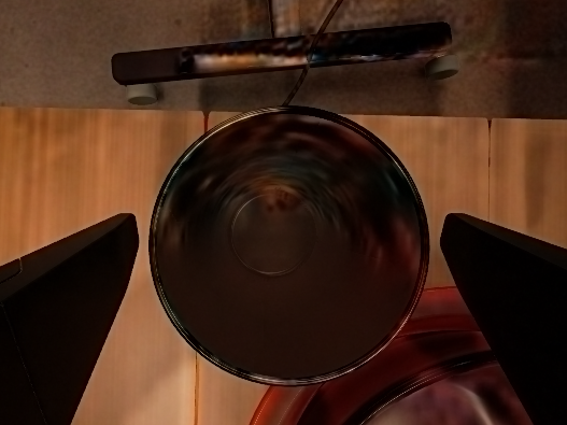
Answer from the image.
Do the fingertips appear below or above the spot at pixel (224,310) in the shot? above
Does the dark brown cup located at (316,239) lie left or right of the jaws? right
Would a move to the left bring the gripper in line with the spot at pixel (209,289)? yes
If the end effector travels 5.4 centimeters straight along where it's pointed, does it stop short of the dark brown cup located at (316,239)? yes
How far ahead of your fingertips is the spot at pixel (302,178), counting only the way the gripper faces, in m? approx. 0.060 meters
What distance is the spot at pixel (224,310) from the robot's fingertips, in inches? approx. 1.7 inches
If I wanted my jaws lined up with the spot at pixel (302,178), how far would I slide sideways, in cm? right: 1.1 centimeters
